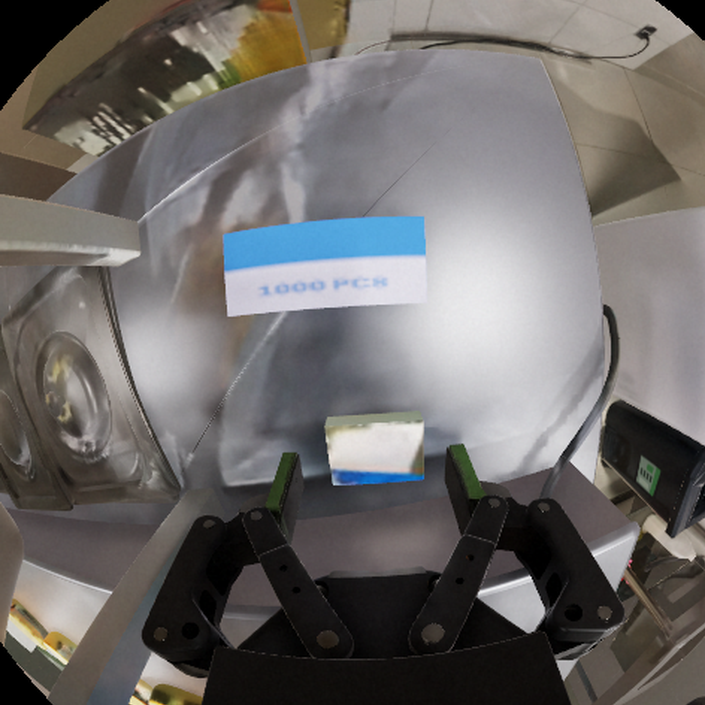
Counting only the direction the gripper points, the spot at pixel (x=30, y=412) is ahead of the jaw tips by 0.8 centimeters.
The distance separating the spot at pixel (x=102, y=457) from the fingertips is 20.3 centimeters.
In the wrist camera view, aligning the jaws with the spot at pixel (x=91, y=277) takes a move of 16.9 centimeters left and 10.5 centimeters up.
Counting only the direction the gripper points, the spot at pixel (x=91, y=277) is ahead of the jaw tips by 2.0 centimeters.
The sideways and vertical offset from the gripper's axis to the spot at pixel (x=30, y=412) is 28.7 centimeters left and 1.5 centimeters up.
